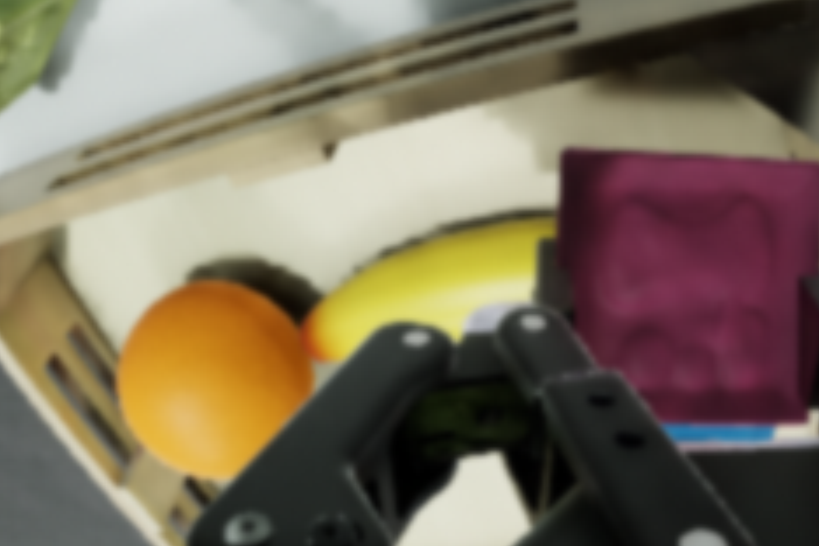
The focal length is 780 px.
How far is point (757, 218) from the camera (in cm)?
14.8
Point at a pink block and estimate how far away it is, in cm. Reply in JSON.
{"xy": [691, 309], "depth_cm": 14.9}
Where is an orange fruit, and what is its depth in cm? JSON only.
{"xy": [208, 362], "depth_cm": 22.8}
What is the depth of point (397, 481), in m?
0.119
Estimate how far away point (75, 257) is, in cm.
27.6
